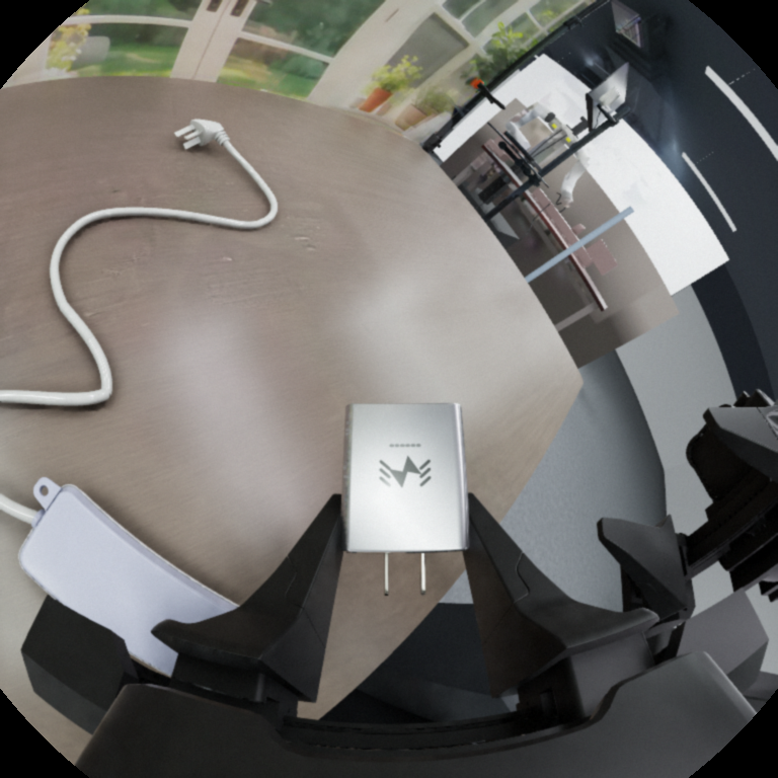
In the wrist camera, up or down from the end effector centerline, how far is the power strip cord? Answer: Up 9.4 cm
How far past the fingertips, in the pointing direction, is the power strip cord? Answer: Around 6.0 cm
How much left-right adjustment before the fingers are lined up with the power strip cord? Answer: Left 20.9 cm
